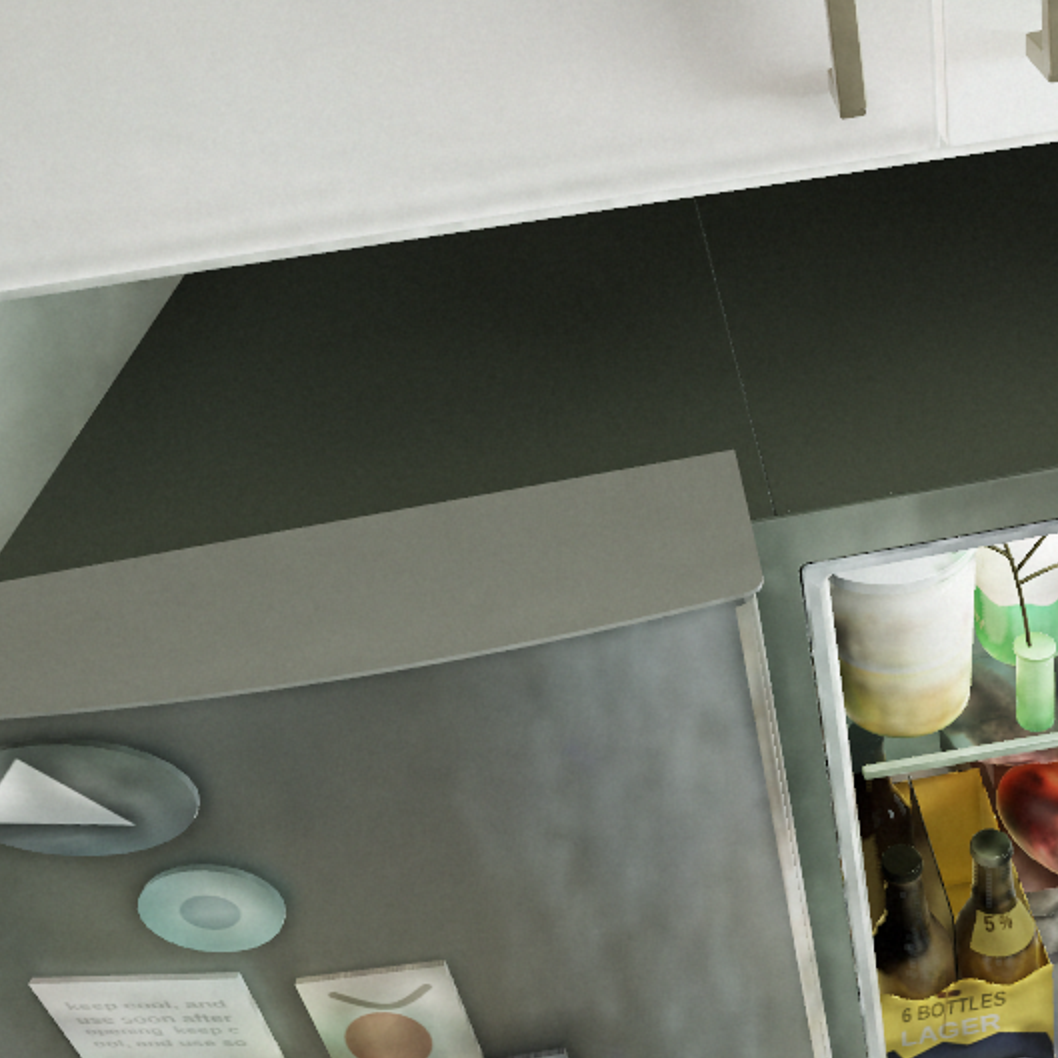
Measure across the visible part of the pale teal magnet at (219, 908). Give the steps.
True span ≈ 5.9 cm
Opposite edges: (138, 908), (285, 908)
Span in the image = 285 − 138 = 147 px
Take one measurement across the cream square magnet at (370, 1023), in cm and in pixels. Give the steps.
True span ≈ 6.5 cm
Opposite edges: (318, 1030), (465, 1012)
Span in the image = √((465 − 318)² + (1030 − 1012)²) = 148 px
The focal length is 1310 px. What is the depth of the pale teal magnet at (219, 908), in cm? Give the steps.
Depth = focal length × true span ÷ span in the image = 1310 × 5.9 ÷ 147 = 52.6 cm
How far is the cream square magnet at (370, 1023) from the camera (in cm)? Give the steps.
Depth = focal length × true span ÷ span in the image = 1310 × 6.5 ÷ 148 = 57.5 cm
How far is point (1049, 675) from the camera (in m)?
0.819
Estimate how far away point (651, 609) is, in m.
0.461
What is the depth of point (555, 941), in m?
0.541
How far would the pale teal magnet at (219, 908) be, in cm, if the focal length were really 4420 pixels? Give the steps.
Depth = focal length × true span ÷ span in the image = 4420 × 5.9 ÷ 147 = 177.4 cm
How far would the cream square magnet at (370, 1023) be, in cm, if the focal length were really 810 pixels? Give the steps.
Depth = focal length × true span ÷ span in the image = 810 × 6.5 ÷ 148 = 35.6 cm
